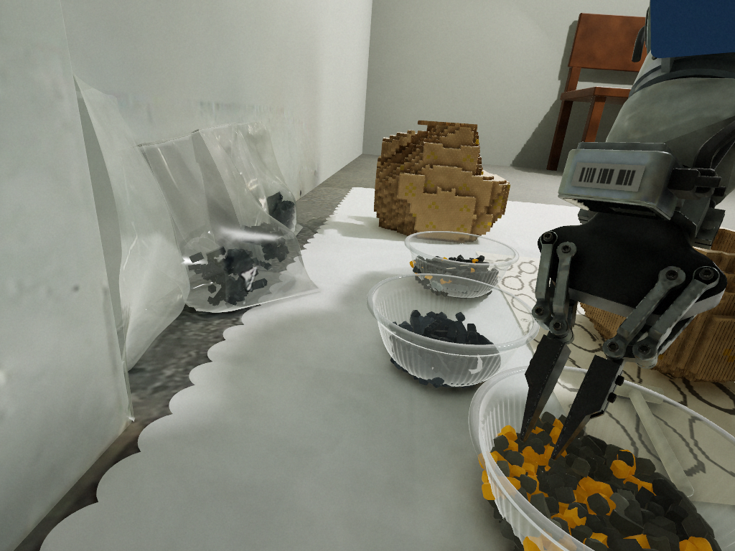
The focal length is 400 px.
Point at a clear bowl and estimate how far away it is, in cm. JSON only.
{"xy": [493, 323], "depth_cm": 39.1}
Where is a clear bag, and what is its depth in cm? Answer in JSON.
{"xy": [219, 270], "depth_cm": 40.0}
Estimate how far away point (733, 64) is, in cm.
21.2
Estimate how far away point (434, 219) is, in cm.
73.4
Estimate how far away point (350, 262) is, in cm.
60.4
